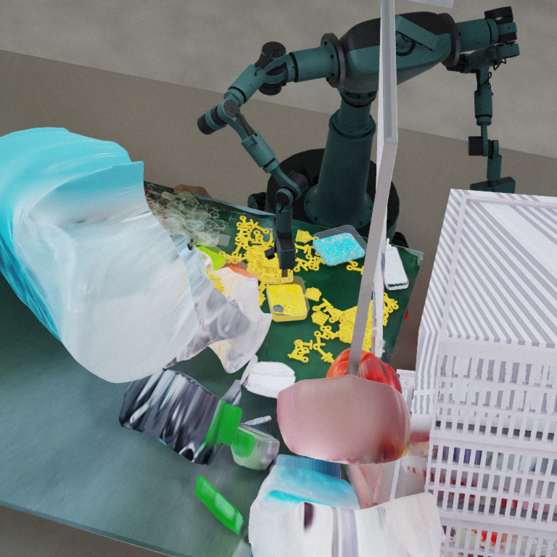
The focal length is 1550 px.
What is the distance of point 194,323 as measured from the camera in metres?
4.19

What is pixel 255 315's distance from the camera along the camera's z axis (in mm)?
4404

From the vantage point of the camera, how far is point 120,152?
438.1 centimetres

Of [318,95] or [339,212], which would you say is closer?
[339,212]

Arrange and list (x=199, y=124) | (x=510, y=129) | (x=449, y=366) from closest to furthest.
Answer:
(x=449, y=366) → (x=199, y=124) → (x=510, y=129)

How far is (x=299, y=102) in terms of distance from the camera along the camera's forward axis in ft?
20.52

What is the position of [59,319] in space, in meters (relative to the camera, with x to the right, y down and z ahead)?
(-0.591, 0.111, 4.177)

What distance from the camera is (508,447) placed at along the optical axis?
3809 mm

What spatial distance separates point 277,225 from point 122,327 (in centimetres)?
61.4

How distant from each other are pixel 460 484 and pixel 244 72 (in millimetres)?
1352

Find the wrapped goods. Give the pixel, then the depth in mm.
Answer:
(133, 306), 4103 mm

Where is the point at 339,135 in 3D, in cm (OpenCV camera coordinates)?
(20.2, -47.8, 516.6)

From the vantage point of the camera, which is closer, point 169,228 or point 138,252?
point 138,252

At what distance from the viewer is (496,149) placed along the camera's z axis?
510.2cm

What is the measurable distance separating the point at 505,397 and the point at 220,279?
3.751 ft

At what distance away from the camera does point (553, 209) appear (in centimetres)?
379.3

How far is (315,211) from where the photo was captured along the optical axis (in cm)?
545.5

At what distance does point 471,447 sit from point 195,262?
3.426 ft

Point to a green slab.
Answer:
[222,504]
